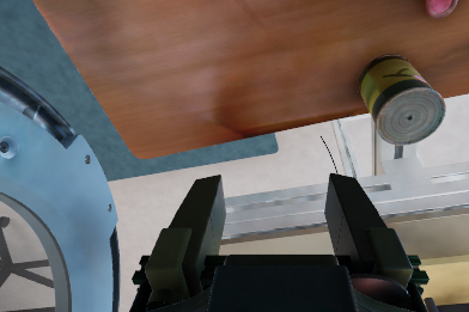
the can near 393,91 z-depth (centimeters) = 18
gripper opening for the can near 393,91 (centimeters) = 4
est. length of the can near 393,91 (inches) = 3
